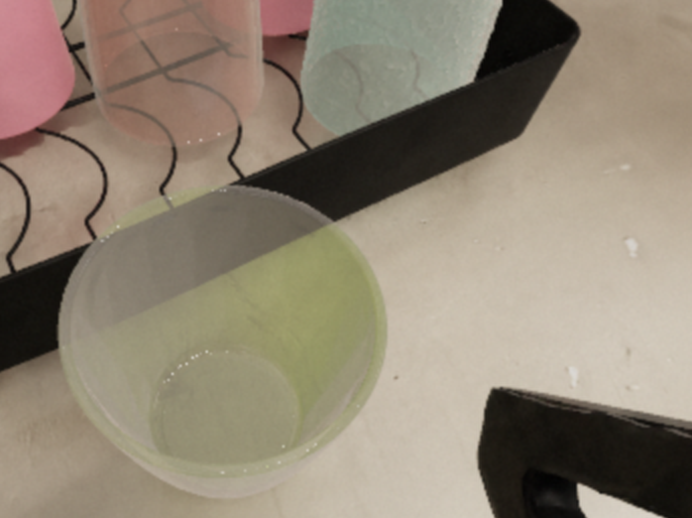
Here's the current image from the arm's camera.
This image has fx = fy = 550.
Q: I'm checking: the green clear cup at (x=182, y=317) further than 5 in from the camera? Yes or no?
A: Yes.
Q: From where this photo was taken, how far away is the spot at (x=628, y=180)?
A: I'd say 32.2 cm.
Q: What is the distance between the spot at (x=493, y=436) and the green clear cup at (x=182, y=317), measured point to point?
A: It comes to 13.7 cm.
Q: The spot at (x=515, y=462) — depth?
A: I'd estimate 8.0 cm.
